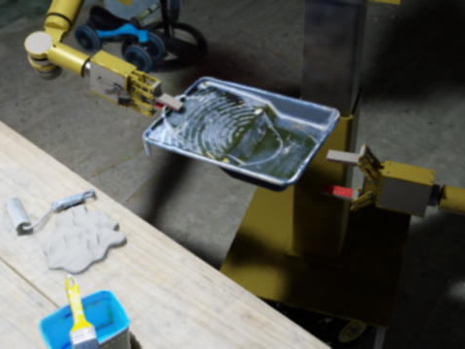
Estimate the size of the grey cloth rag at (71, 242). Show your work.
Actual size ≈ 15.8 cm
Edge pixels: (47, 258), (110, 218)
Size in the image = √((110 - 47)² + (258 - 218)²) = 75 px
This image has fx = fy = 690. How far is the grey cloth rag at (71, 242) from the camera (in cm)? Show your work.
Depth = focal length × actual size / size in the image = 690 × 15.8 / 75 = 145.4 cm
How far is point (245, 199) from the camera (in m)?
2.605
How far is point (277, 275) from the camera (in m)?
1.977
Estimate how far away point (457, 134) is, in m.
2.901
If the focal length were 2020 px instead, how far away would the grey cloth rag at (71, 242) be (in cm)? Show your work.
Depth = focal length × actual size / size in the image = 2020 × 15.8 / 75 = 425.5 cm
